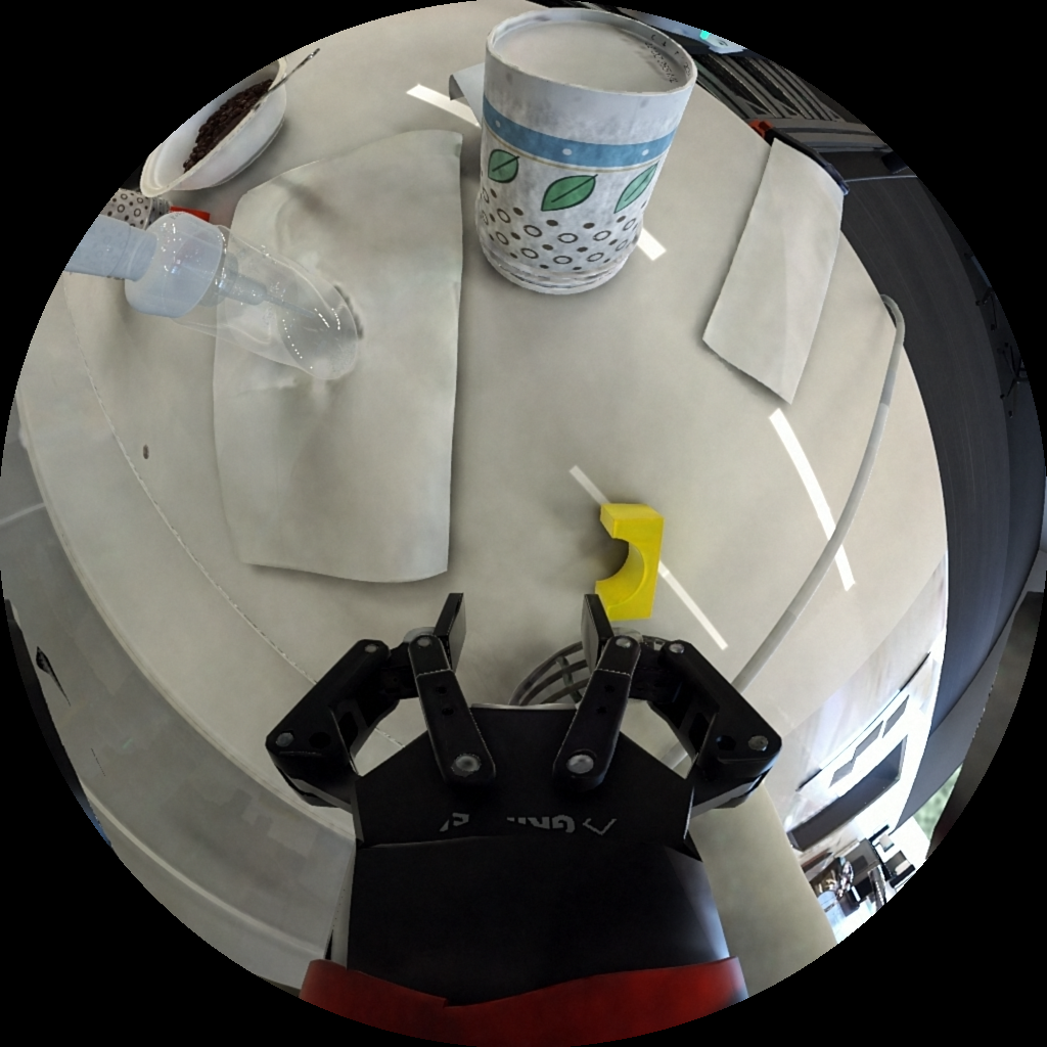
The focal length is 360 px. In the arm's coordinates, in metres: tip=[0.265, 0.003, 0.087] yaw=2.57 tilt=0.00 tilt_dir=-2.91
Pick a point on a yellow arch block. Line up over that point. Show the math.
Yellow arch block: at (636, 526)
Going straight down, the gripper lands at: (523, 562)
Offset right in the picture ≈ 0.058 m
Offset up in the picture ≈ 0.034 m
Picture right, in the arm's axes = (cos(yaw), sin(yaw)) = (cos(2.57), sin(2.57)) = (-0.841, 0.541)
Picture up, in the arm's axes = (-sin(yaw), cos(yaw)) = (-0.541, -0.841)
Move = offset right × picture right + offset up × picture up = 0.058 × (-0.841, 0.541) + 0.034 × (-0.541, -0.841) = (-0.067, 0.003) m
Goal = tip + move = (0.265, 0.003) + (-0.067, 0.003) = (0.198, 0.006) m
Length of the move = √((-0.067)² + 0.003²) = 0.067 m
Lined up before moving (within 0.02 m)? 0.067 ≥ 0.02, so no
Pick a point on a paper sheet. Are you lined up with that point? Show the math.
Paper sheet: at (770, 325)
Going straight down, the gripper lands at: (523, 562)
Offset right in the picture ≈ 0.156 m
Offset up in the picture ≈ 0.159 m
Picture right, in the arm's axes = (cos(yaw), sin(yaw)) = (cos(2.57), sin(2.57)) = (-0.841, 0.541)
Picture up, in the arm's axes = (-sin(yaw), cos(yaw)) = (-0.541, -0.841)
Move = offset right × picture right + offset up × picture up = 0.156 × (-0.841, 0.541) + 0.159 × (-0.541, -0.841) = (-0.217, -0.049) m
Goal = tip + move = (0.265, 0.003) + (-0.217, -0.049) = (0.048, -0.046) m
Length of the move = √((-0.217)² + (-0.049)²) = 0.222 m
Lined up (within 0.02 m)? 0.222 ≥ 0.02, so no
